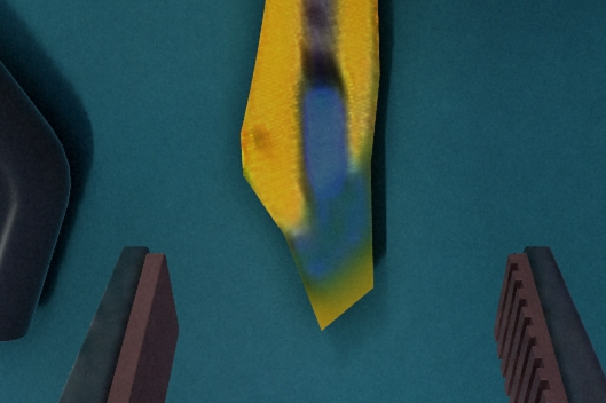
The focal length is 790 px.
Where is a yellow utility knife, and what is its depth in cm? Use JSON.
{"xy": [320, 7], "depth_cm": 20.5}
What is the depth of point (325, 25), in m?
0.207
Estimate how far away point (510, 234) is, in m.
0.237
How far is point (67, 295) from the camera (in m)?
0.241
